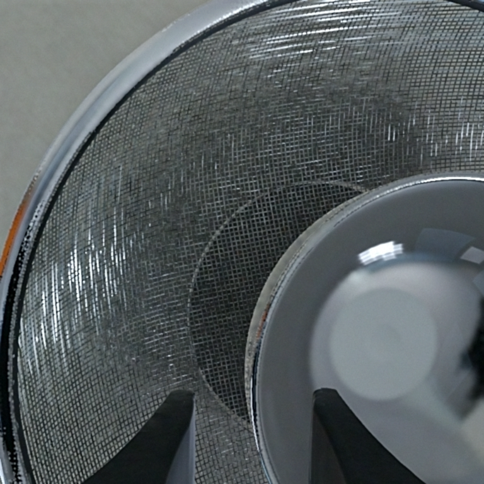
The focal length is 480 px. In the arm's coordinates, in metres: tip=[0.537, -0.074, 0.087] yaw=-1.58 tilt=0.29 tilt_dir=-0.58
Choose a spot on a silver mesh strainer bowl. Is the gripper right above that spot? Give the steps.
Silver mesh strainer bowl: pixel (117, 87)
Spot straight below the gripper: (217, 340)
Gap right in the picture ≈ -0.035 m
Gap up in the picture ≈ 0.083 m
Picture right, in the arm's axes = (cos(yaw), sin(yaw)) = (cos(-1.58), sin(-1.58)) = (-0.009, -1.000)
Picture up, in the arm's axes = (-sin(yaw), cos(yaw)) = (1.000, -0.009)
Move = gap right × picture right + gap up × picture up = -0.035 × (-0.009, -1.000) + 0.083 × (1.000, -0.009) = (0.083, 0.034) m
Target = tip + move = (0.537, -0.074) + (0.083, 0.034) = (0.620, -0.040) m
Distance to move = √(0.083² + 0.034²) = 0.090 m
Lined up (within 0.02 m)? 0.090 ≥ 0.02, so no
